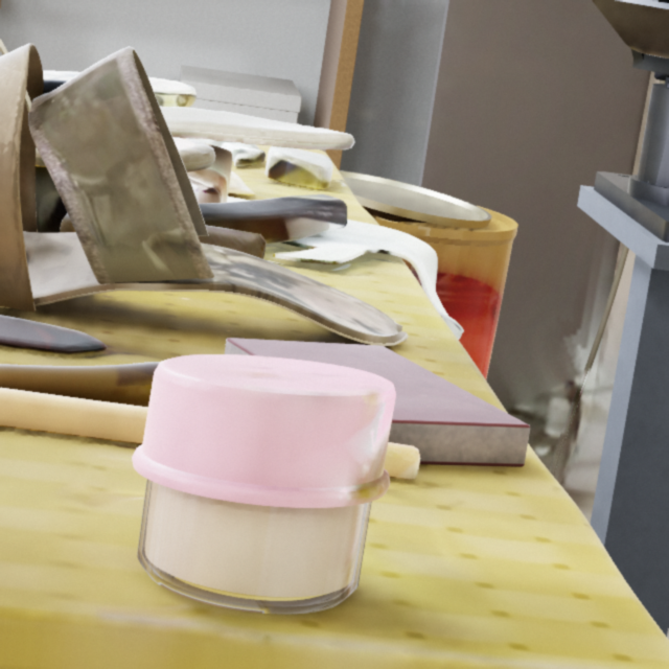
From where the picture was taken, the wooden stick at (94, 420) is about sixty centimetres away.
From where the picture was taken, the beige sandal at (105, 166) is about seventy-five centimetres away.
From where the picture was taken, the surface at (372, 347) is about seventy-two centimetres away.
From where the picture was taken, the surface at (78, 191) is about seventy-five centimetres away.
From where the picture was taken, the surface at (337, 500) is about forty-seven centimetres away.
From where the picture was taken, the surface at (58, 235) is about eighty-two centimetres away.
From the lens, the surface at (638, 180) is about one hundred fourteen centimetres away.
